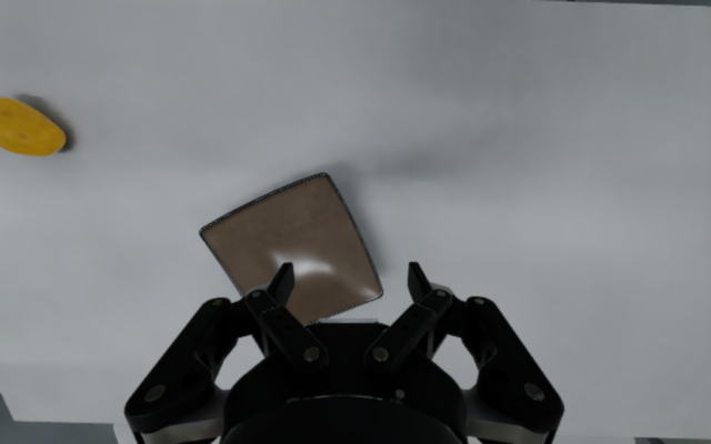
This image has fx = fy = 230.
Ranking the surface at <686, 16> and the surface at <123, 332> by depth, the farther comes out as the surface at <123, 332>.
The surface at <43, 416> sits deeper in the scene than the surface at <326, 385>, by 42.5 cm.
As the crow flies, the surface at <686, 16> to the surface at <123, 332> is 103.8 cm.
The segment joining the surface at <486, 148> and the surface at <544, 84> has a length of 11.4 cm.
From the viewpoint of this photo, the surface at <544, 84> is 33.1 cm away.
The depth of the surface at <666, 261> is 40.2 cm.
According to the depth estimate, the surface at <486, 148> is 35.4 cm from the camera.
